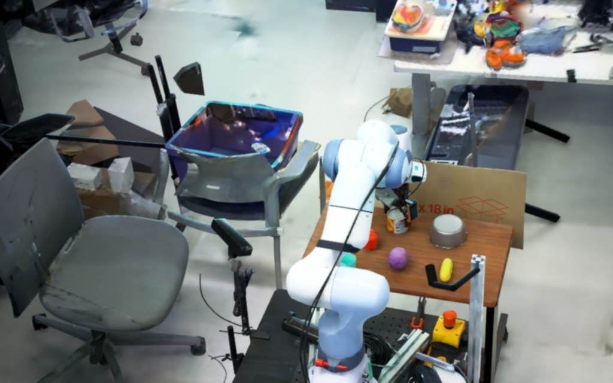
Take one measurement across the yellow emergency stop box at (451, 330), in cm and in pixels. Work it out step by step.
Physical size ≈ 11.0 cm
Opposite edges: (447, 350), (456, 313)
Size in the image = √((456 - 447)² + (350 - 313)²) = 38 px
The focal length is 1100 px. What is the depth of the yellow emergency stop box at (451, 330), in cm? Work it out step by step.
Depth = focal length × physical size / size in the image = 1100 × 11.0 / 38 = 318.4 cm
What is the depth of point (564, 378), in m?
3.865
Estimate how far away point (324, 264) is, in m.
2.630
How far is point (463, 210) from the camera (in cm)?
342.9
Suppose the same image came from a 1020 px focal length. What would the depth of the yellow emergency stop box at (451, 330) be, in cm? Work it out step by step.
Depth = focal length × physical size / size in the image = 1020 × 11.0 / 38 = 295.3 cm
